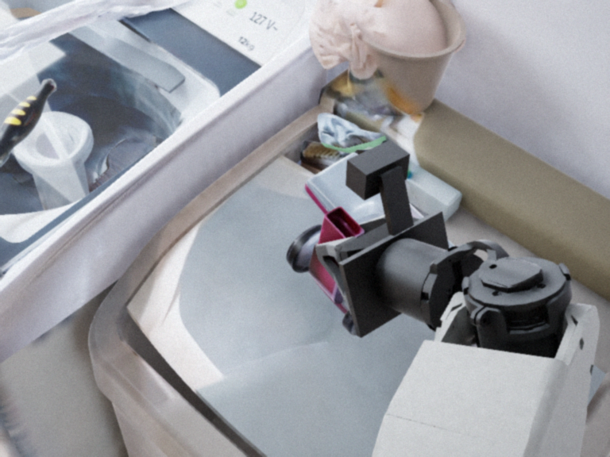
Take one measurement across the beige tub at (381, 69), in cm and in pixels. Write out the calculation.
Physical size ~ 12.3 cm
Edge pixels: (353, 58), (451, 58)
Size in pixels = 451 - 353 = 98 px
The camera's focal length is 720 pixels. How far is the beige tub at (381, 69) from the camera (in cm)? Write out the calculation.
Distance = focal length * physical size / size in pixels = 720 * 12.3 / 98 = 90.4 cm
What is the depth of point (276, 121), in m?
0.972
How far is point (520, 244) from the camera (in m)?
0.896
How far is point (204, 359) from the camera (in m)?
0.765
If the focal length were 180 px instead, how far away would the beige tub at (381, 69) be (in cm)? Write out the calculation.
Distance = focal length * physical size / size in pixels = 180 * 12.3 / 98 = 22.6 cm
